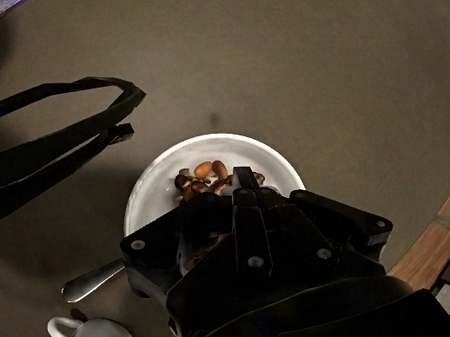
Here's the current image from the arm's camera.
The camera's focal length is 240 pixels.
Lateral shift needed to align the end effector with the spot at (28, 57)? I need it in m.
0.254 to the left

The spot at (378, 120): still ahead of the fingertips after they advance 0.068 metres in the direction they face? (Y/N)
Y

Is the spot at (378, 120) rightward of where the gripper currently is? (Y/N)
Y

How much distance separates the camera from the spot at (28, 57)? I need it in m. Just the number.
0.253

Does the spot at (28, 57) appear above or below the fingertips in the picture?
above

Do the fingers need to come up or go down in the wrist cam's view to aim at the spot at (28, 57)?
up

